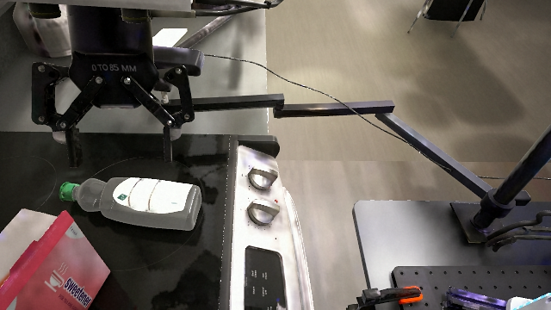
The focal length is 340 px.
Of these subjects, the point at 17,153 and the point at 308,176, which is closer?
the point at 17,153

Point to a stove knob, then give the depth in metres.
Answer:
[256, 209], 0.600 metres

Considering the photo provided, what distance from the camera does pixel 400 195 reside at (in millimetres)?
1807

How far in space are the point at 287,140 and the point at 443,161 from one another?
1408mm

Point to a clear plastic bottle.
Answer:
[119, 194]

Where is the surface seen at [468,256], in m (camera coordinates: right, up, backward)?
(0.349, -0.183, -0.610)

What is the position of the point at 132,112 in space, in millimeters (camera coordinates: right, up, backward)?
(-325, 97, -766)

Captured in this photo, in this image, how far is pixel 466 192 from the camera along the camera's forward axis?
1.851 meters

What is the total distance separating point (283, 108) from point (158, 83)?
0.796 feet

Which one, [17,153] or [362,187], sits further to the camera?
[362,187]

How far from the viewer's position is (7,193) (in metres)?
0.596

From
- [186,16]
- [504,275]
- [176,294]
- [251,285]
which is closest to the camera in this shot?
[186,16]

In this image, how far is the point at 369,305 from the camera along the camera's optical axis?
0.521 metres

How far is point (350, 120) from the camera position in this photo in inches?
86.21

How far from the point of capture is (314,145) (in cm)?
202.2

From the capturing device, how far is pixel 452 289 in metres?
0.529

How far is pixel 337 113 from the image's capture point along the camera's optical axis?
0.706m

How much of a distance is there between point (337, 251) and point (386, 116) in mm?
993

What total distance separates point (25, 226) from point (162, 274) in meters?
0.198
